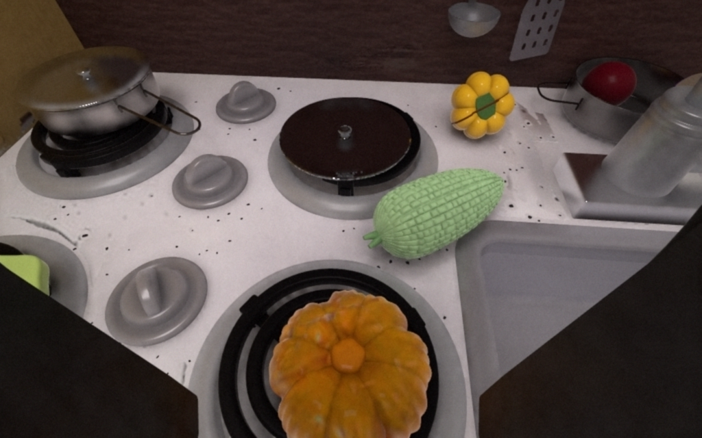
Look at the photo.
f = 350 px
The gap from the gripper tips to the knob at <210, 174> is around 196 millimeters.
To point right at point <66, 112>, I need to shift 186 millimeters left and 118 millimeters up.
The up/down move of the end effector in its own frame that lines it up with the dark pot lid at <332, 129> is 112 millimeters up.
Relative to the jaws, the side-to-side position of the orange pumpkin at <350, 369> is 3 millimeters right.
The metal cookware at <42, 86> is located 309 millimeters from the end effector's fingertips.
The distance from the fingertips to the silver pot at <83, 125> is 262 millimeters.
